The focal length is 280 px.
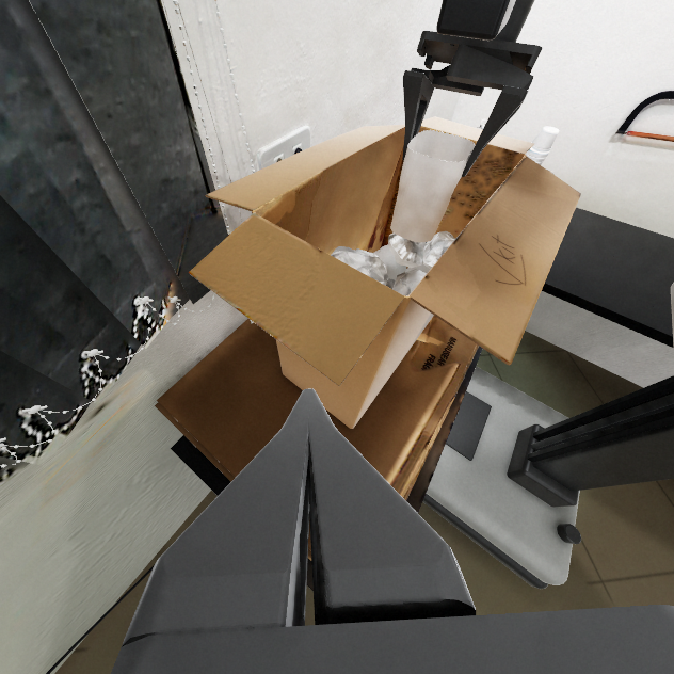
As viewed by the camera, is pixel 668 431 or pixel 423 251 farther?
pixel 668 431

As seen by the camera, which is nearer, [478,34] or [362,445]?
[478,34]

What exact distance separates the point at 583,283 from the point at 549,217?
0.588 metres

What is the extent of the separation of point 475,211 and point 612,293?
1.815 feet

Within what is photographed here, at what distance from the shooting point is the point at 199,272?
0.208m

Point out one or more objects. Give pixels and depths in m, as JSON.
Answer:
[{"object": "brown cardboard box", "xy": [313, 308], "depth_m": 0.191}, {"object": "tall white container", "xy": [413, 219], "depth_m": 0.339}]

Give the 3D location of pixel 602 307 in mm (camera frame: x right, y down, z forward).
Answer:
(610, -78, 677)

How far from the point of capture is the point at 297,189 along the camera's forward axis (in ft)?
0.846

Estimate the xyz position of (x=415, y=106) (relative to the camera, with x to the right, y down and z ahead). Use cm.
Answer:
(7.8, -23.7, 26.6)

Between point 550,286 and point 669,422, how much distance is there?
338 millimetres

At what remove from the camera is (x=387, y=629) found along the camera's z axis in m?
0.036

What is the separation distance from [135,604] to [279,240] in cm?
109.7

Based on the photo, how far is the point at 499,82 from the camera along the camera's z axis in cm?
23.1

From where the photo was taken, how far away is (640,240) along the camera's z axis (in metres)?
0.833

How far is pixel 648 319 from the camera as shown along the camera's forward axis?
666 mm

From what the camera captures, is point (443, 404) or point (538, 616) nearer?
point (538, 616)

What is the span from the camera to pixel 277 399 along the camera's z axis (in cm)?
47.8

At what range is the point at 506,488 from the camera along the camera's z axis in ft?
2.742
